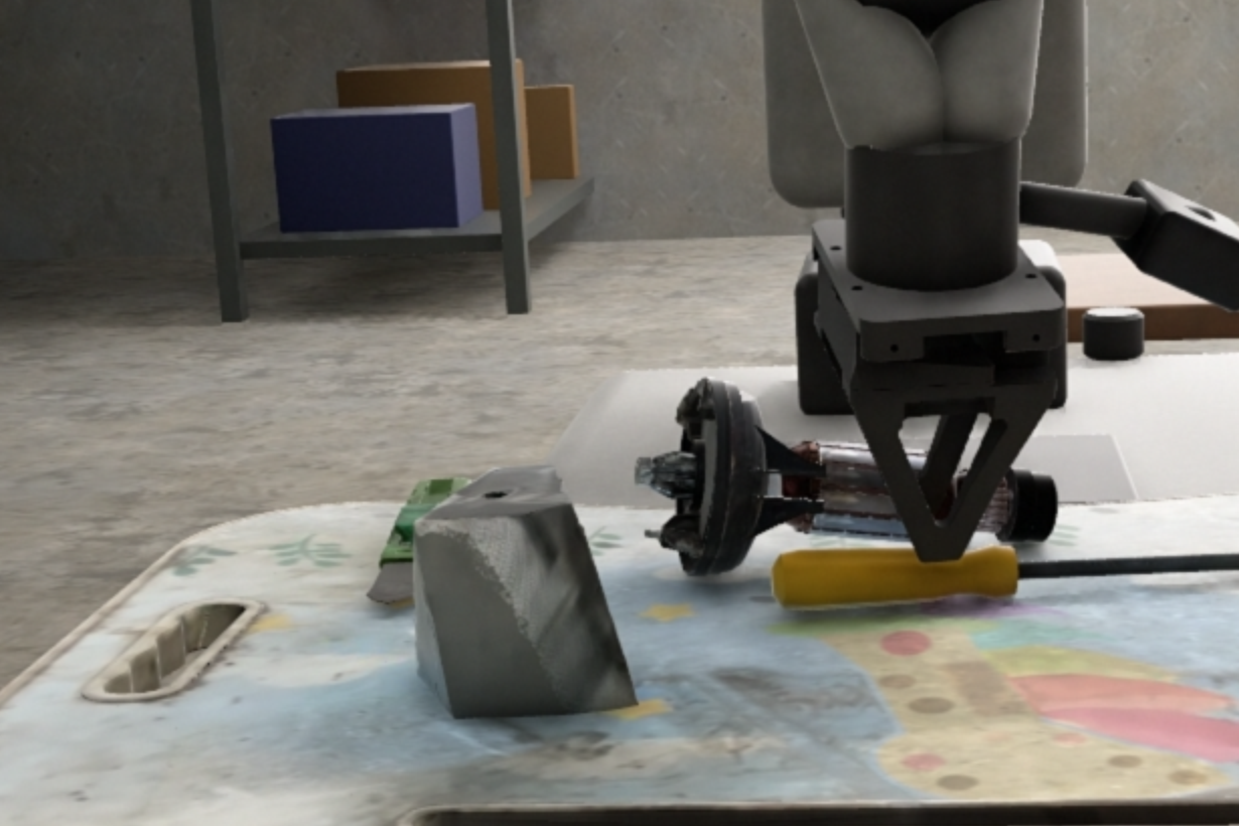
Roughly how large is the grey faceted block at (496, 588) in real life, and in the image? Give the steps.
Physical span ≈ 7.8 cm
Endpoints: (464, 487), (538, 716)
Span in the image = √((538 - 464)² + (716 - 487)²) = 241 px
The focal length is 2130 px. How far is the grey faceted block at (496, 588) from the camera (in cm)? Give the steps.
Depth = focal length × physical span / span in the image = 2130 × 7.8 / 241 = 68.9 cm
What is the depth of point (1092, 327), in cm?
138.9
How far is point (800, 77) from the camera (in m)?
1.107
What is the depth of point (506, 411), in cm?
228.4
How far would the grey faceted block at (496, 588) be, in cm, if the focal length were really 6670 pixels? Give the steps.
Depth = focal length × physical span / span in the image = 6670 × 7.8 / 241 = 215.9 cm
